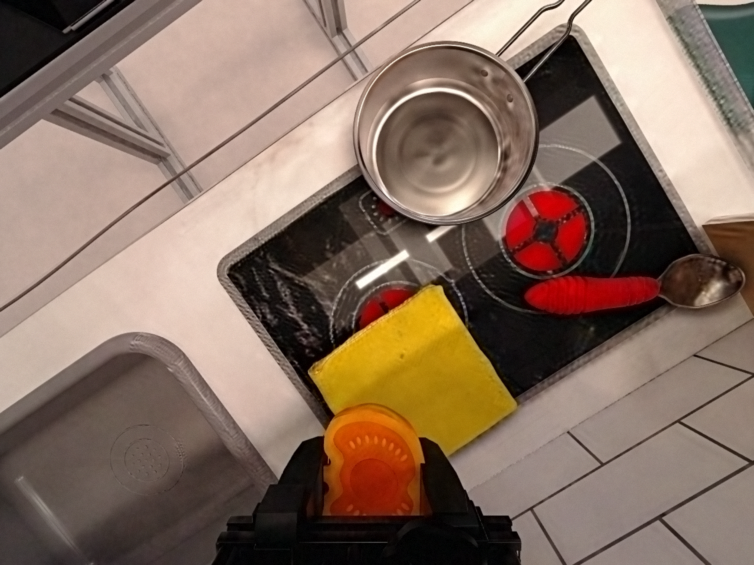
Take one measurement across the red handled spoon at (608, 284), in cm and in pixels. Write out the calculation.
Actual size ≈ 13.2 cm
Edge pixels: (529, 288), (745, 278)
Apparent size = √((745 - 529)² + (288 - 278)²) = 216 px
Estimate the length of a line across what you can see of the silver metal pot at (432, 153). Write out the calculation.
Actual size ≈ 8.8 cm
Edge pixels: (380, 67), (538, 122)
Apparent size = √((538 - 380)² + (122 - 67)²) = 167 px
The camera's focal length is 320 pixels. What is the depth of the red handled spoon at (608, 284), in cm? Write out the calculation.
Distance from the camera = focal length · actual size / apparent size = 320 · 13.2 / 216 = 19.6 cm
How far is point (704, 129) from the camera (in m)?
0.204
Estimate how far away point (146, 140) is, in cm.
61.7
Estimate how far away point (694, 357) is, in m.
0.214
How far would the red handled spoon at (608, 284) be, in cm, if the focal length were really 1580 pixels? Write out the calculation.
Distance from the camera = focal length · actual size / apparent size = 1580 · 13.2 / 216 = 96.6 cm
